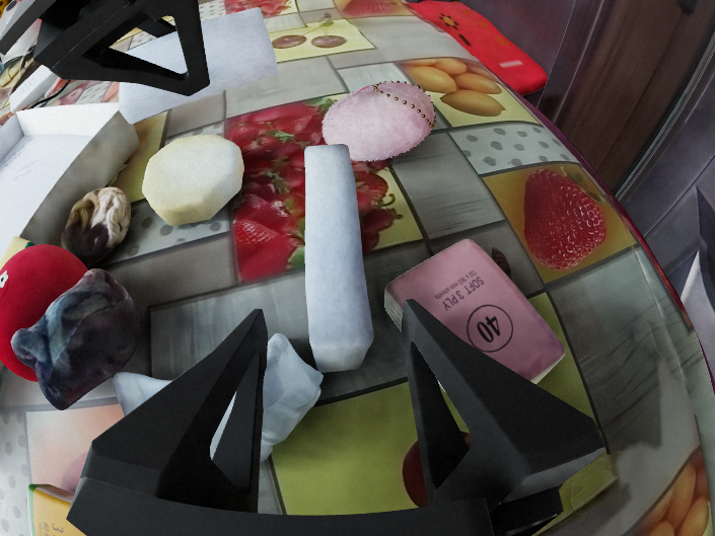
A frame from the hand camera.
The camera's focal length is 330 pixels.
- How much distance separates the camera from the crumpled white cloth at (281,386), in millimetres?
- 105 mm.
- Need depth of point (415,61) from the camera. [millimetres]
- 279 mm.
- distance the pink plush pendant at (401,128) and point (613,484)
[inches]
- 9.0 in.
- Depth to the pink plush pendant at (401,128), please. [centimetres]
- 16.4 cm.
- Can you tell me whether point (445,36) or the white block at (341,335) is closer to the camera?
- The white block at (341,335).
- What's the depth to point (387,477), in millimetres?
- 122 mm.
